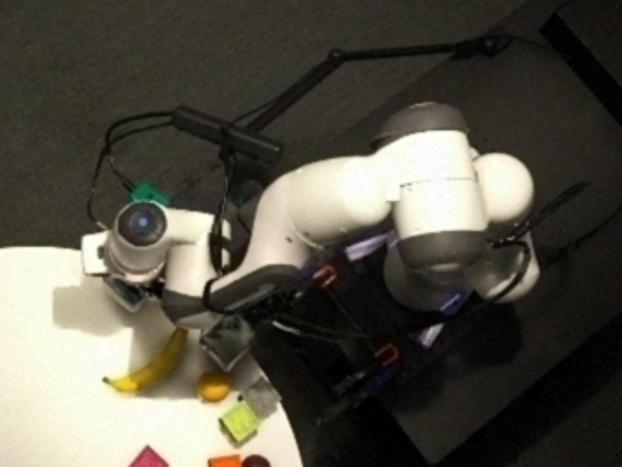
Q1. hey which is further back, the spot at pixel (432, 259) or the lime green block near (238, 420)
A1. lime green block near (238, 420)

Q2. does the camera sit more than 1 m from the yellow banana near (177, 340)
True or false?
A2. true

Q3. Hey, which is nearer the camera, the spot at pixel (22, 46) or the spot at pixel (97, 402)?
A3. spot at pixel (97, 402)

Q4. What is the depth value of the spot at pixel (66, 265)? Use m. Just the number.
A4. 1.94

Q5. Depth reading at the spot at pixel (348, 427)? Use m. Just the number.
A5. 2.69

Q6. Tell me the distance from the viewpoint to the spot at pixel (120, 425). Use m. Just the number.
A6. 1.88

